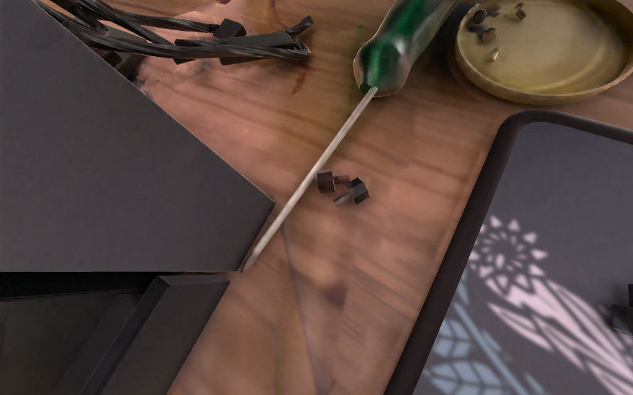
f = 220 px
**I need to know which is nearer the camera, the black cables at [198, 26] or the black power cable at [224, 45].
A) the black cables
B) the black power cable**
B)

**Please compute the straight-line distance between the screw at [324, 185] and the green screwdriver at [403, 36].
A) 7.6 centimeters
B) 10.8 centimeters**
A)

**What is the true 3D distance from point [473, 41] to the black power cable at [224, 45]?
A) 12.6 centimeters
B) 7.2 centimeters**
A)

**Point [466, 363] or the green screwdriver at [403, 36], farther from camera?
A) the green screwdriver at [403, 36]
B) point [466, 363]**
A)

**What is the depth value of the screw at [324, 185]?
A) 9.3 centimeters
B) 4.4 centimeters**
A)

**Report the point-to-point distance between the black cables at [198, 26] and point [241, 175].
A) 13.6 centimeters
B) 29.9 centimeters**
A)

